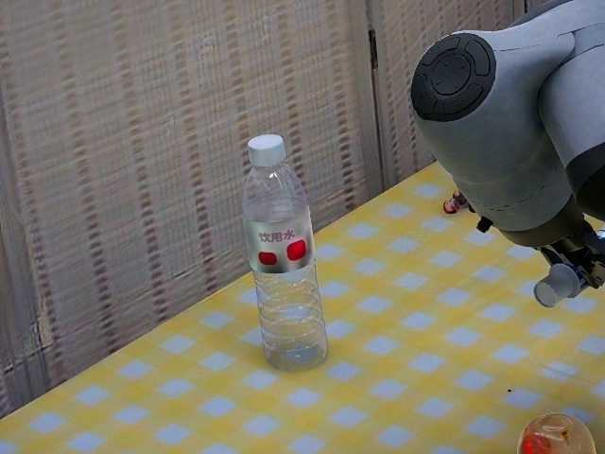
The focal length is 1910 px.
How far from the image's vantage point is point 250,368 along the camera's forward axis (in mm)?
1801

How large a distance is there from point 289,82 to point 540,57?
75.8cm

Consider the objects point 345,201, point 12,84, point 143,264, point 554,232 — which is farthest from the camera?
point 345,201

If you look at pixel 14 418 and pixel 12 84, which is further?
pixel 12 84

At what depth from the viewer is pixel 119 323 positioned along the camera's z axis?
6.758 feet

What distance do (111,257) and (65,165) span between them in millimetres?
126

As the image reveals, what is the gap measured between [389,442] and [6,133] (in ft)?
1.695

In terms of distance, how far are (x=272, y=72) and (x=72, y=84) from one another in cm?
25.2

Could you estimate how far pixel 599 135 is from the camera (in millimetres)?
1334

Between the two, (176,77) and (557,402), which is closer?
(557,402)

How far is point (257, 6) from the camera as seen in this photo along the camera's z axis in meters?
2.041

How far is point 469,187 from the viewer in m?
1.452

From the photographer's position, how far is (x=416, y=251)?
197.3cm

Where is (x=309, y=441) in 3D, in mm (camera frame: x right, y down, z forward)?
(6, 189, 1682)

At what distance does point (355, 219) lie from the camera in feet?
6.718

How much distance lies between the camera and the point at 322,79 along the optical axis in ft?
6.981

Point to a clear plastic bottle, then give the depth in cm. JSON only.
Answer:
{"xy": [289, 336], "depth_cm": 177.1}

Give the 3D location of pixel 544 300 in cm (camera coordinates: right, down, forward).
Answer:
(20.6, 6.2, 162.9)
